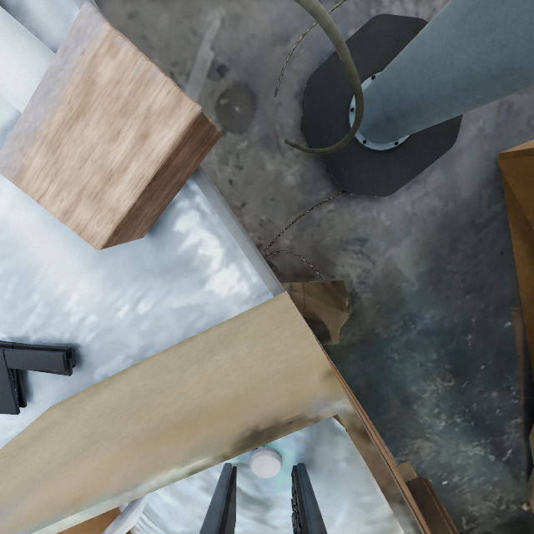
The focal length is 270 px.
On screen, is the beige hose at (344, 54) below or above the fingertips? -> The beige hose at (344, 54) appears above the fingertips in the image.
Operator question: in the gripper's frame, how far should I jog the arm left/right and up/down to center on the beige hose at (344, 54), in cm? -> Move the gripper 9.6 centimeters right and 39.3 centimeters up.
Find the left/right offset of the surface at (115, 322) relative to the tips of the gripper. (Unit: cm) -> Something like 11.6 centimeters left.
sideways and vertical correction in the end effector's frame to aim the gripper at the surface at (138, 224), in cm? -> To line the gripper up with the surface at (138, 224) in its own frame, it should move 7.5 centimeters left and 13.7 centimeters up.
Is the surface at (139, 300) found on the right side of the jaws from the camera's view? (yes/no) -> no
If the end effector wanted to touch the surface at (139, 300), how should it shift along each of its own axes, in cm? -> In the end effector's frame, the offset from the fingertips to the surface at (139, 300) is 9.5 centimeters left, 9.3 centimeters up and 6.0 centimeters forward.
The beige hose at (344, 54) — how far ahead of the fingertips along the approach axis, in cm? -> Something like 14.6 centimeters.
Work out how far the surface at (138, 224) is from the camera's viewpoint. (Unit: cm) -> Maybe 15.9 centimeters.
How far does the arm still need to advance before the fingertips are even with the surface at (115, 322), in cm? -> The surface at (115, 322): 6.8 centimeters.
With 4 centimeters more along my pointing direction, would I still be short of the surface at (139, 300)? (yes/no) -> yes
